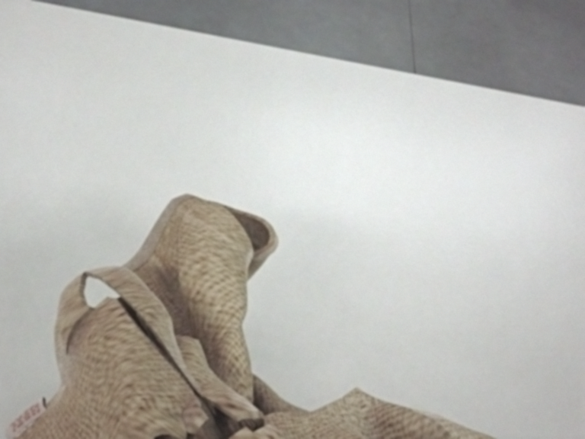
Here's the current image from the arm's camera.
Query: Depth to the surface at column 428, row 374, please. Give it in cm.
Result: 44.5
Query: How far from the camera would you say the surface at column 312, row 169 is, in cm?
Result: 50.8
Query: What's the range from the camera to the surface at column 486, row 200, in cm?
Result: 53.5
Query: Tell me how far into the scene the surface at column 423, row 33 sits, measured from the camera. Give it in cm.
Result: 182.7
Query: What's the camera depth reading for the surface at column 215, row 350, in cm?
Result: 24.2
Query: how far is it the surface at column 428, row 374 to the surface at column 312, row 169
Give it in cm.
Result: 18.9
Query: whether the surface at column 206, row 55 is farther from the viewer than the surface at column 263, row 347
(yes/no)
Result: Yes
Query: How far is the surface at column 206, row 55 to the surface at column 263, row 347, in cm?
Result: 27.1
